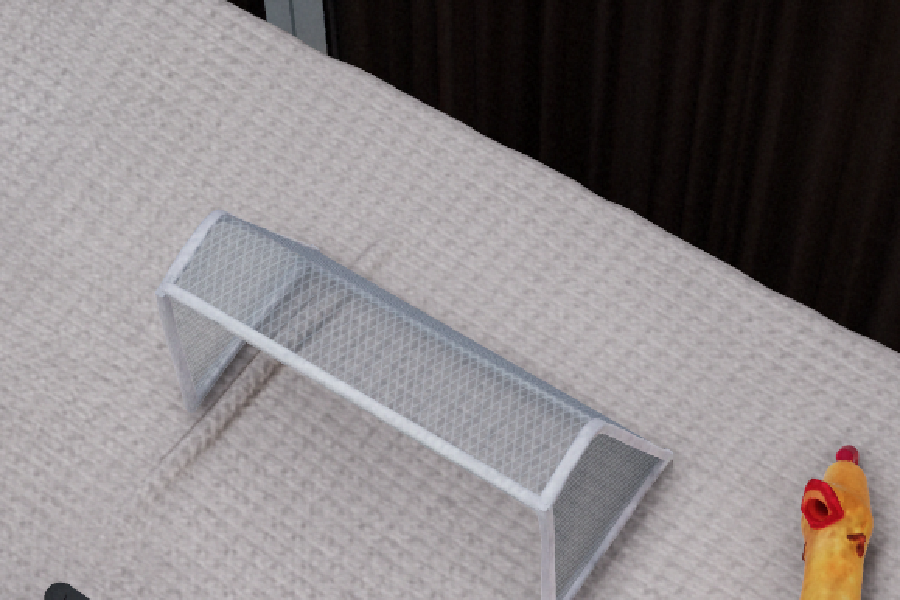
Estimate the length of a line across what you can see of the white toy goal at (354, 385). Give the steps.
Real span ~ 23.3 cm
Opposite edges: (166, 273), (612, 540)
Span in the image = sqrt((612 - 166)**2 + (540 - 273)**2) = 520 px
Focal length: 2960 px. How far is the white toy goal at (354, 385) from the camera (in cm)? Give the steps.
Depth = focal length * real span / span in the image = 2960 * 23.3 / 520 = 132.6 cm
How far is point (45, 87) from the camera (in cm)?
145.6
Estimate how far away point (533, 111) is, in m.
1.939
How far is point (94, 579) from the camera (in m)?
1.346
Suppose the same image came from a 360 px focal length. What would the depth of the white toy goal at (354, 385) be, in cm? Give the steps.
Depth = focal length * real span / span in the image = 360 * 23.3 / 520 = 16.1 cm
